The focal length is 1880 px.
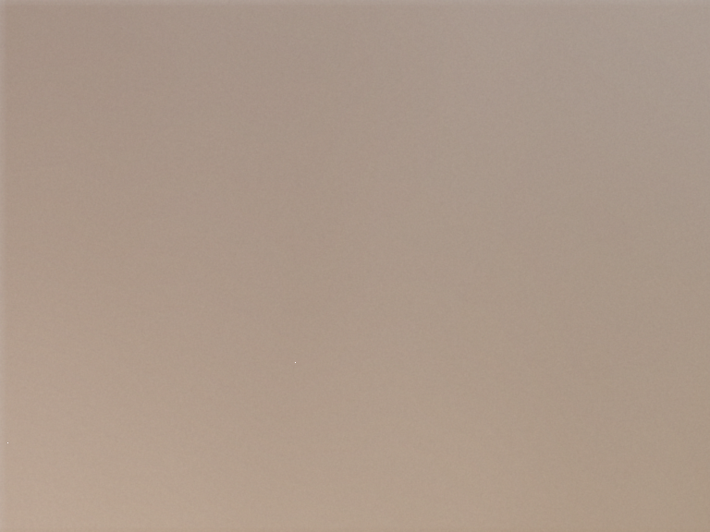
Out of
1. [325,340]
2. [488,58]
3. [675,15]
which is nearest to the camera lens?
[675,15]

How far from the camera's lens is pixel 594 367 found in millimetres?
1723

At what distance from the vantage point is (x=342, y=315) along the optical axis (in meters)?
1.851

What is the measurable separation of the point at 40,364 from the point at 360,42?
2.328ft

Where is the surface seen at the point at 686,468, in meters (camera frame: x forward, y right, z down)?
(1.742, 0.307, 0.188)

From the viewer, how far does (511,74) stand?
61.74 inches

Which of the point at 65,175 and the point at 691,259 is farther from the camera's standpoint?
the point at 65,175

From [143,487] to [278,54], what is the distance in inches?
27.82

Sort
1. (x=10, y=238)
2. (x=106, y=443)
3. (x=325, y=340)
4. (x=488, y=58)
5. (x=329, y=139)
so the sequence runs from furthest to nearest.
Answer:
(x=106, y=443) > (x=10, y=238) > (x=325, y=340) > (x=329, y=139) > (x=488, y=58)

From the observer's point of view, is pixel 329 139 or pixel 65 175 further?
pixel 65 175

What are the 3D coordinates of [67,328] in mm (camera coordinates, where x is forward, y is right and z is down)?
(2087, -319, 69)

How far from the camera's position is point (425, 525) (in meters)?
1.982

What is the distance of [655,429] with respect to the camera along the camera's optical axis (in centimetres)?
173.2

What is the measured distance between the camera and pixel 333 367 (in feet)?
6.246

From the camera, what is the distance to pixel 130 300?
200.2 centimetres

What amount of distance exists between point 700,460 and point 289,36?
539 mm

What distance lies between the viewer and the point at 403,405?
1.885 metres

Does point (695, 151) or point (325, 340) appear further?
point (325, 340)

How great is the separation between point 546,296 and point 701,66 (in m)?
0.308

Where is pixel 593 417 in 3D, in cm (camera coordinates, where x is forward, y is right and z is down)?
(176.3, 22.3, 14.3)

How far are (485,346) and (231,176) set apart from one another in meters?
0.294

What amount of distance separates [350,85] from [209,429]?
551mm

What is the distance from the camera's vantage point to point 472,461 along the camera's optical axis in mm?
1884
